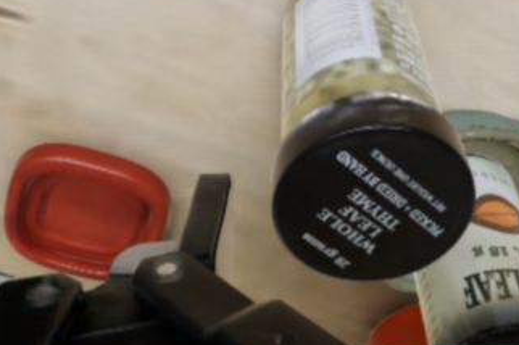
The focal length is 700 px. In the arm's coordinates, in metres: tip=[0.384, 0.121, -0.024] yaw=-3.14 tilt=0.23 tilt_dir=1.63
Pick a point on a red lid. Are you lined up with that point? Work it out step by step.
Red lid: at (124, 208)
Where the gripper would land: (403, 173)
Gap right in the image: about -0.098 m
Gap up in the image: about -0.089 m
Image right, in the arm's axes = (cos(yaw), sin(yaw)) = (cos(-3.14), sin(-3.14)) = (-1.000, -0.002)
Image up, in the arm's axes = (-sin(yaw), cos(yaw)) = (0.002, -1.000)
Move = gap right * image right + gap up * image up = -0.098 * (-1.000, -0.002) + (-0.089) * (0.002, -1.000) = (0.098, 0.089) m
Goal = tip + move = (0.384, 0.121) + (0.098, 0.089) = (0.482, 0.210) m
Distance to move = sqrt(0.098^2 + 0.089^2) = 0.132 m
Lined up (within 0.02 m)? 0.132 >= 0.02, so no
